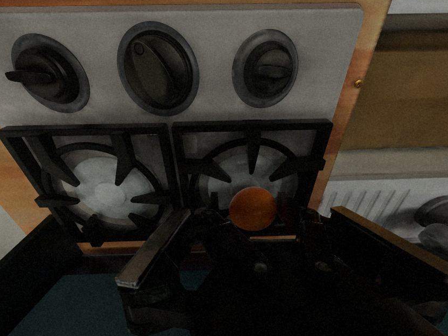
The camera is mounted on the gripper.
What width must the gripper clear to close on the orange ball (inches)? About 1.7 inches, judging by the image.
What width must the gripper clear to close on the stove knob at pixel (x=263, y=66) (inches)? About 1.4 inches, judging by the image.
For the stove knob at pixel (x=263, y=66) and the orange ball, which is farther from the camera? The orange ball.
